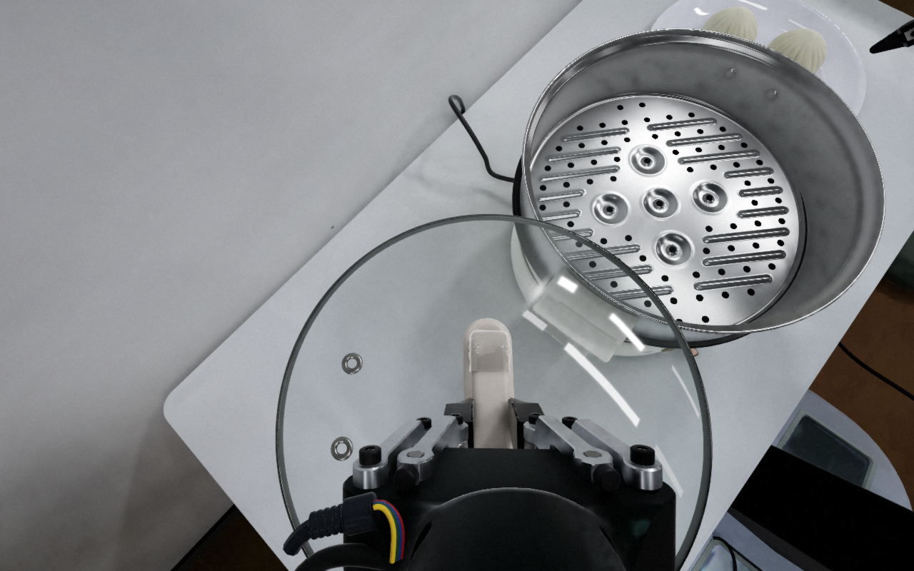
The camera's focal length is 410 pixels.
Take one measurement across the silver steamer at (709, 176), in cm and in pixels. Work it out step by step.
Real size ≈ 30.2 cm
Edge pixels: (564, 67), (853, 284)
Size in pixels = √((853 - 564)² + (284 - 67)²) = 361 px
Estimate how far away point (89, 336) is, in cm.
39.1
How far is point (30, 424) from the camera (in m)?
0.405
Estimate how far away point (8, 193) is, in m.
0.269
